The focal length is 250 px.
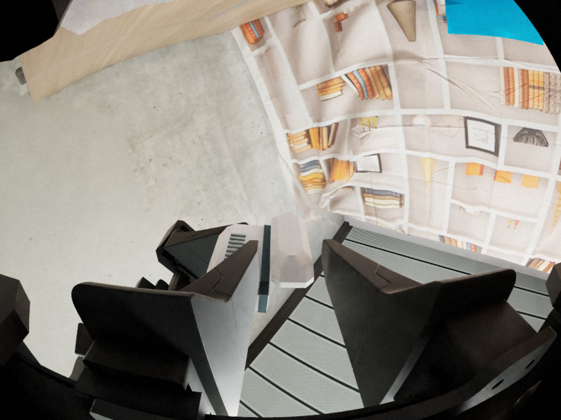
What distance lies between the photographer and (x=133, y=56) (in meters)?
0.58

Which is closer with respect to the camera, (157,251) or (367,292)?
(367,292)

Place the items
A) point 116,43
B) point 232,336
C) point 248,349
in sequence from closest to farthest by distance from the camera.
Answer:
point 232,336 < point 116,43 < point 248,349

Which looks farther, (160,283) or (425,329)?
(160,283)

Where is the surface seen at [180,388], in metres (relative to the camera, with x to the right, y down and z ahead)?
(-0.018, 0.032, 0.035)

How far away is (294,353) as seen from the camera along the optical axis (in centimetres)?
130.0

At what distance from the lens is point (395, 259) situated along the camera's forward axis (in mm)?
1666

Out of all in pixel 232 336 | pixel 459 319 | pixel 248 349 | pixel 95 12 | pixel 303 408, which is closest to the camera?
pixel 459 319

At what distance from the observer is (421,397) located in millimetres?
37

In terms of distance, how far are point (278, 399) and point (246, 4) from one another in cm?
166.2

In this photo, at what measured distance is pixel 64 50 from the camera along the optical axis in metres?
0.24

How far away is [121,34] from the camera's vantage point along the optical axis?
335mm

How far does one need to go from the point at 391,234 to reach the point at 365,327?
1.98m

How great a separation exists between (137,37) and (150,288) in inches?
22.37

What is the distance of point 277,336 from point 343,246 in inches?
60.42

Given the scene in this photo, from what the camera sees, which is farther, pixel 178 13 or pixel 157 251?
pixel 178 13

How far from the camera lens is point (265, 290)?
0.11m

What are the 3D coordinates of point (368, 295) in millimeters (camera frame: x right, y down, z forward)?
(25, 24, 65)

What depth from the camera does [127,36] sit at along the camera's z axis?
365 mm

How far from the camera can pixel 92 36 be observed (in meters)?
0.26

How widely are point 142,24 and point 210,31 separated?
16.96 inches

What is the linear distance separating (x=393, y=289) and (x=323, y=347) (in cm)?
147.3

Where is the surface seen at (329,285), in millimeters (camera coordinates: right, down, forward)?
(20, 31, 97)
